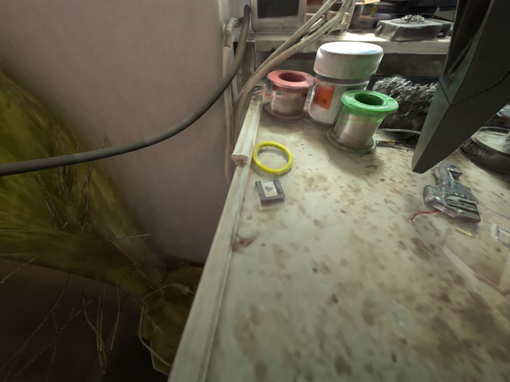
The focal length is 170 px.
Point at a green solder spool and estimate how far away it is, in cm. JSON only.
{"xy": [365, 111], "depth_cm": 8.7}
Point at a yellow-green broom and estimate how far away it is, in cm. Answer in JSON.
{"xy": [62, 202], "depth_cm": 20.0}
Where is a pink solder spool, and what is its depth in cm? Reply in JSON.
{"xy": [286, 83], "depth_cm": 11.1}
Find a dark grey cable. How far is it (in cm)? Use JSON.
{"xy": [162, 137], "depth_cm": 12.9}
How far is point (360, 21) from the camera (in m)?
0.16
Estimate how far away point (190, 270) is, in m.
0.51
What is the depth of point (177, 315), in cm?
42.7
